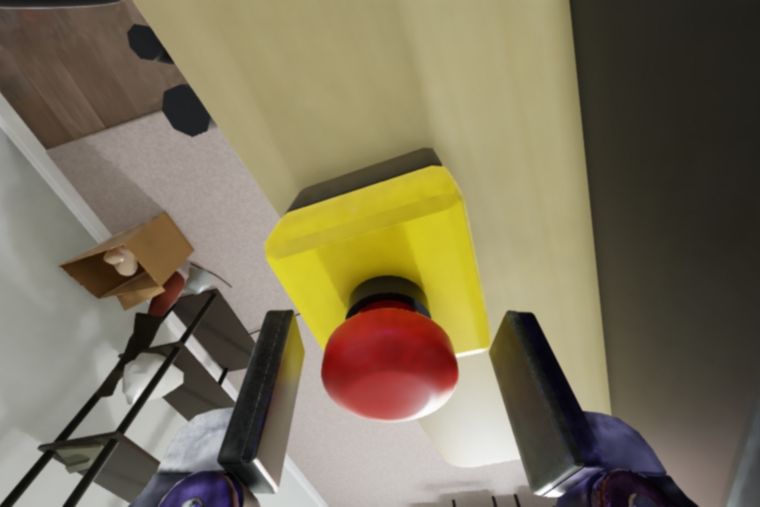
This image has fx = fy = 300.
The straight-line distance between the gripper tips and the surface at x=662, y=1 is 105 mm.
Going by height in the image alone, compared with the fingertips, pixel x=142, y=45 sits higher.
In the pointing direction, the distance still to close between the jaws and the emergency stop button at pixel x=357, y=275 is 13 mm.
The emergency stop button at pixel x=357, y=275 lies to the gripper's left.
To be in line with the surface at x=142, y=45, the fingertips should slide 112 mm left.
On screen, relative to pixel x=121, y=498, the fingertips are higher.
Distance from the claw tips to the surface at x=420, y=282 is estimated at 16 mm.
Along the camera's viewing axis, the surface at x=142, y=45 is 137 mm out.
